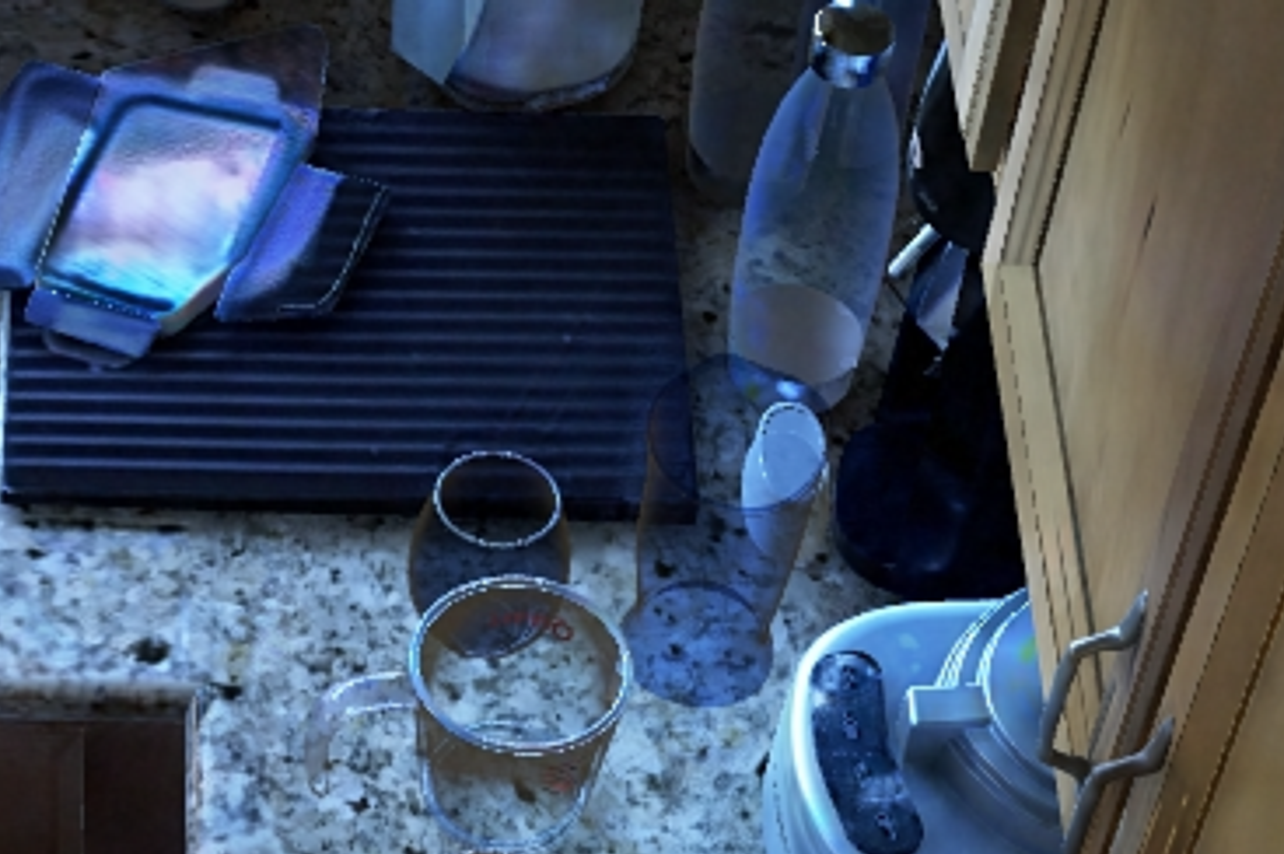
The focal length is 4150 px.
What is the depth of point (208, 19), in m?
2.58
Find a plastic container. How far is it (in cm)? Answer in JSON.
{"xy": [211, 134], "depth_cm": 247.7}
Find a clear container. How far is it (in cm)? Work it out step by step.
Location: (687, 624)
Edge pixels: (666, 699), (758, 364)
Size in the image = sqrt((758 - 666)^2 + (699 - 364)^2) = 347 px
Physical size ≈ 19.9 cm
Distance from the camera = focal length * physical size / size in the image = 4150 * 19.9 / 347 = 238.0 cm
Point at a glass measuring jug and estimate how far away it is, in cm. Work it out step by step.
Location: (533, 684)
Edge pixels: (431, 818), (514, 577)
Size in the image = sqrt((514 - 431)^2 + (818 - 577)^2) = 255 px
Physical size ≈ 13.8 cm
Distance from the camera = focal length * physical size / size in the image = 4150 * 13.8 / 255 = 224.6 cm
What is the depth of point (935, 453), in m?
2.27
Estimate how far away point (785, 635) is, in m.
2.34
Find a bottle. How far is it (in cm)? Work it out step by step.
Location: (844, 155)
Edge pixels: (748, 183), (895, 213)
Size in the image = sqrt((895 - 748)^2 + (213 - 183)^2) = 150 px
Physical size ≈ 8.4 cm
Distance from the camera = focal length * physical size / size in the image = 4150 * 8.4 / 150 = 232.4 cm
